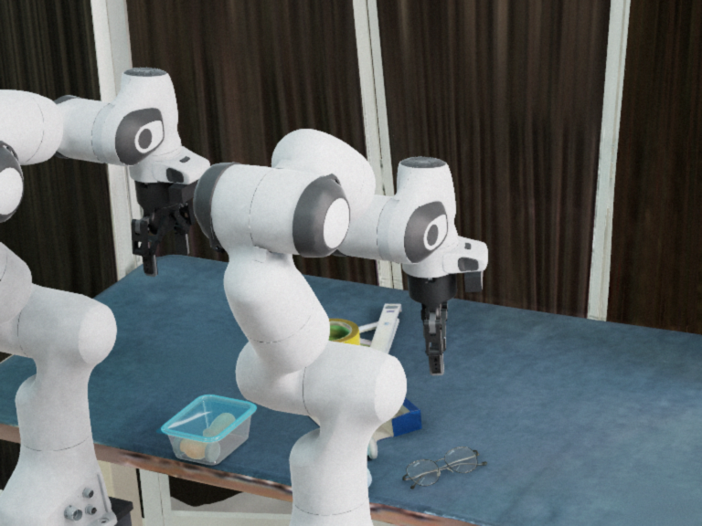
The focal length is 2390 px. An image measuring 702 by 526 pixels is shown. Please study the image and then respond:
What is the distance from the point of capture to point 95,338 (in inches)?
140.45

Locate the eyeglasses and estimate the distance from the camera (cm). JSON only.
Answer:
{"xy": [426, 477], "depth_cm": 379.1}

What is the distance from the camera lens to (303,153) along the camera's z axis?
3.211m

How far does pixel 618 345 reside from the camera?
165.10 inches

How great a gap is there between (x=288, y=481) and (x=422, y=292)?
1.386ft

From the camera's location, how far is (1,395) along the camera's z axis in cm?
419.1

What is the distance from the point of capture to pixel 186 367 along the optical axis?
4.240 metres

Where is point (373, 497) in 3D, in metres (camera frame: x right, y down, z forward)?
(0.035, 0.370, 3.767)

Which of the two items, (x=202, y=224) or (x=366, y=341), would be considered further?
(x=366, y=341)

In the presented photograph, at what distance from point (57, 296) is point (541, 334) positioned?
1.023 metres

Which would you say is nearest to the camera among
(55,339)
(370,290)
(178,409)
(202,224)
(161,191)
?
(202,224)

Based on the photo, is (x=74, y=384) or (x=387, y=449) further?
(x=387, y=449)

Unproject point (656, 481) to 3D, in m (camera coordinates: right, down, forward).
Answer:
(0.480, 0.343, 3.746)

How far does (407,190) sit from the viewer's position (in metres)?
3.527

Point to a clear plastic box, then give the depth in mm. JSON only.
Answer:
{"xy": [218, 451], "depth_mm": 3887}

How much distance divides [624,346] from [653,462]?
0.422m

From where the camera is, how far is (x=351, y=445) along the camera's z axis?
338.5 cm

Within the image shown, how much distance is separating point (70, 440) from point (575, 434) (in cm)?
83.1

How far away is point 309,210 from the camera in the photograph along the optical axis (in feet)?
10.202
